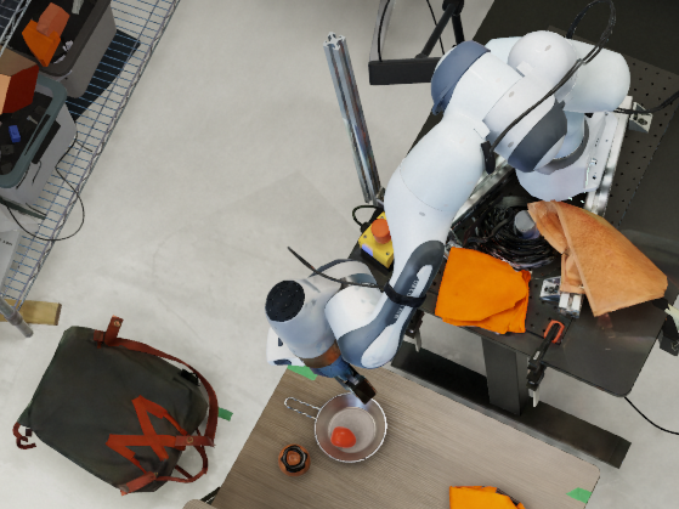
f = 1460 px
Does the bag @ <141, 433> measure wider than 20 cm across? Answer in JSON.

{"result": true}

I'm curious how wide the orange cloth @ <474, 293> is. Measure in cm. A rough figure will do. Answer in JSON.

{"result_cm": 17}

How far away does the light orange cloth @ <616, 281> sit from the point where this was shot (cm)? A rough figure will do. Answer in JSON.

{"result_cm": 268}

